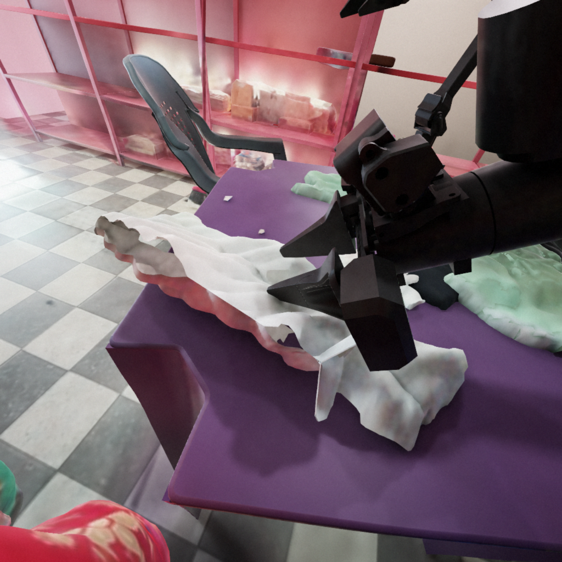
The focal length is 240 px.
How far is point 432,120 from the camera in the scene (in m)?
0.725

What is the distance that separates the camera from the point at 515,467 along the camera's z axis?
194 millimetres

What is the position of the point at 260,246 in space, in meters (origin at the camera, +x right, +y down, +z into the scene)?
(-0.026, -0.043, 0.305)

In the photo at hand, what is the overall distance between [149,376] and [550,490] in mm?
366

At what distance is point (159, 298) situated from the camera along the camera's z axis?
10.76 inches

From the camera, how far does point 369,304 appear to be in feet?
0.370

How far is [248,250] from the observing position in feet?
0.968

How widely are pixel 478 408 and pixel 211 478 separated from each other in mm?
240

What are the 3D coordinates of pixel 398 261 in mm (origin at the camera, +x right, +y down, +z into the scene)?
(81, -13, 165)

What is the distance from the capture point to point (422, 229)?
0.499 ft

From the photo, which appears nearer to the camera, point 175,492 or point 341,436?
point 175,492

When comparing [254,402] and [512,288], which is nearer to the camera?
[254,402]

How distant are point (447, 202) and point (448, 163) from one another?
190.7cm

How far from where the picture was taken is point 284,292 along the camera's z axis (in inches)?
7.69

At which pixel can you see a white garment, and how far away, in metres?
[212, 275], 0.207 metres

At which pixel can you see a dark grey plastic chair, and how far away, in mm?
(144,67), 708 mm

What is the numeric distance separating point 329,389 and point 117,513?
15.6cm

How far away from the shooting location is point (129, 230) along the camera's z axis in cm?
27.9

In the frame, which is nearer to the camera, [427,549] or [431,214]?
[431,214]
